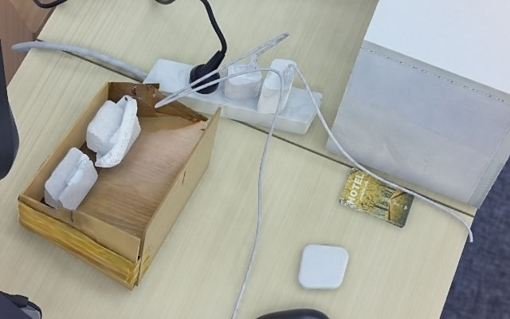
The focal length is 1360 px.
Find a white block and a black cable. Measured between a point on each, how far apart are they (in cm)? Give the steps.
White block: pixel (110, 146), depth: about 162.8 cm
Black cable: pixel (214, 21), depth: about 166.5 cm
Gap across the image: about 19.7 cm
Depth gap = 166.5 - 162.8 = 3.7 cm
Total distance = sqrt(gap across the image^2 + depth gap^2) = sqrt(19.7^2 + 3.7^2) = 20.0 cm
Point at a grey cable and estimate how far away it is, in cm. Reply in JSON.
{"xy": [28, 45], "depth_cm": 173.3}
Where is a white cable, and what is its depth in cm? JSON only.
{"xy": [276, 41], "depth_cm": 167.1}
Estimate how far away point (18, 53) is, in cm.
200.5
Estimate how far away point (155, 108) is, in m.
1.665
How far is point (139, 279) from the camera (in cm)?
157.2
